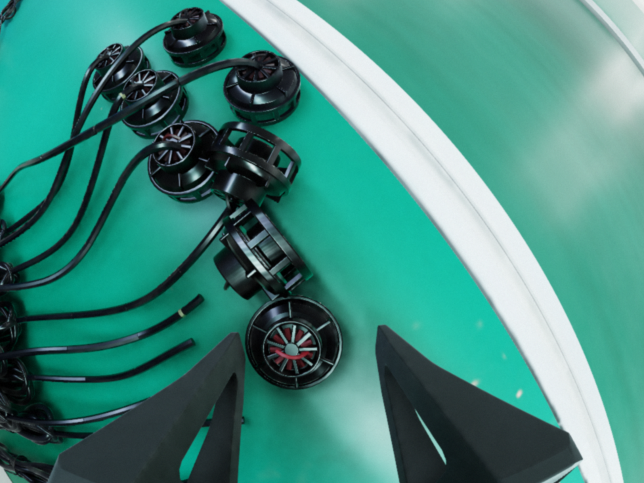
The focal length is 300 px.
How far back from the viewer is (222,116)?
0.470 feet

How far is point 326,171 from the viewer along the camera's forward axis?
140 millimetres

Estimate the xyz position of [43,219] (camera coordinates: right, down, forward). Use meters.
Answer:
(-0.175, -0.013, 0.131)

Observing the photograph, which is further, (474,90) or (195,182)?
(474,90)

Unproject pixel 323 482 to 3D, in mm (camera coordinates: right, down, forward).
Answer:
(1, 120, 115)

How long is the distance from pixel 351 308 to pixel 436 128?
103mm

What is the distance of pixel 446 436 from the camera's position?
0.047 meters

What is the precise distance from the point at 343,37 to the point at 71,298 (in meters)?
0.221

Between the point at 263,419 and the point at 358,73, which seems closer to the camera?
the point at 263,419

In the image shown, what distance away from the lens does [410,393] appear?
68 mm

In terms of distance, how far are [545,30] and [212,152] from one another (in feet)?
1.030

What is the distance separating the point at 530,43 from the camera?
0.171 meters

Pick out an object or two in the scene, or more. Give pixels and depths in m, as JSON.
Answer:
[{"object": "black round housing", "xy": [293, 348], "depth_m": 0.101}]

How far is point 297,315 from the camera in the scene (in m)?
0.111

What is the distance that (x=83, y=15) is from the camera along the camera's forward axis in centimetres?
16.1

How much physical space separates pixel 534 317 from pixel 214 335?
0.166 m

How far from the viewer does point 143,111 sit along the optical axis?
0.403ft
